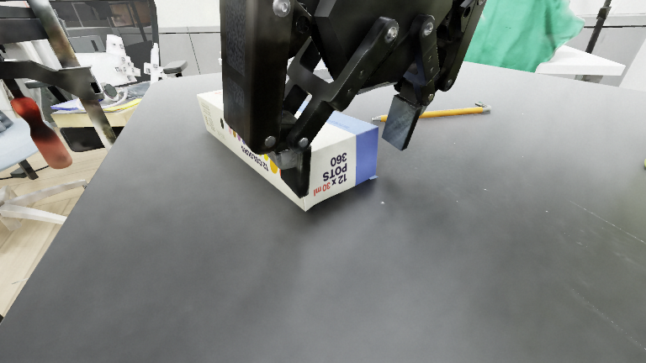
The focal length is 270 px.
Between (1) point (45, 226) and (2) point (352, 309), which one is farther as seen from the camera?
(1) point (45, 226)

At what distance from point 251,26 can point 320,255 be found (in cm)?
11.5

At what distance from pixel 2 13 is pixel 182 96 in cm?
21.9

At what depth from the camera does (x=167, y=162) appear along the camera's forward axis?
25.5cm

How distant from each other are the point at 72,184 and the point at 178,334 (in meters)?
1.796

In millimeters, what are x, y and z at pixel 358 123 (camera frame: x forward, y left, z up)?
(205, -27, 45)

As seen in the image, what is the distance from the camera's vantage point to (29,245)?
4.112 ft

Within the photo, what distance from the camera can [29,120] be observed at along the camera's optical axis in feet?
1.115

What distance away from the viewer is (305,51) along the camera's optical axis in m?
0.128

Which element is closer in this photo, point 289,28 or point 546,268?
point 289,28

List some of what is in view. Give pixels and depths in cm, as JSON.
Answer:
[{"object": "pale blue chair", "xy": [16, 205], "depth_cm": 119.6}]

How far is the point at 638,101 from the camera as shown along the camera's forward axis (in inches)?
13.81

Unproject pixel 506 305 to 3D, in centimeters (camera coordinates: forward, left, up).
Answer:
(12.2, -8.4, -5.7)

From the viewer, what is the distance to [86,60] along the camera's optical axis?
1.287 metres

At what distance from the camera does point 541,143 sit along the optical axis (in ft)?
0.850

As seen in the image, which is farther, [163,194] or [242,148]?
[242,148]

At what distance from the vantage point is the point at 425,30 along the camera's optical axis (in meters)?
0.122

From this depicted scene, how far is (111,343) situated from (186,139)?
9.08 inches
